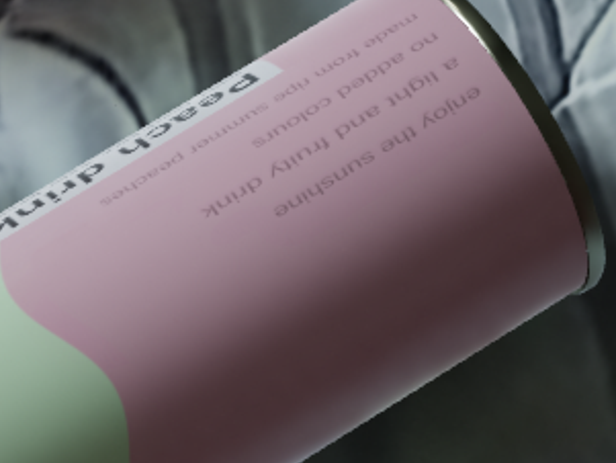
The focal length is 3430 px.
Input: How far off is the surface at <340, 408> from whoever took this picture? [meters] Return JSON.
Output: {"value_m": 0.568}
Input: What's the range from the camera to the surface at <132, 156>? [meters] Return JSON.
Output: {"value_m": 0.568}
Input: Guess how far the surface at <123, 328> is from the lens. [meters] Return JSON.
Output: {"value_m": 0.549}
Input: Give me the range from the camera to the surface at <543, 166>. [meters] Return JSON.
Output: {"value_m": 0.566}
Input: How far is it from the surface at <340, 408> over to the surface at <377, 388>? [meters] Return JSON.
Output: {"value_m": 0.007}
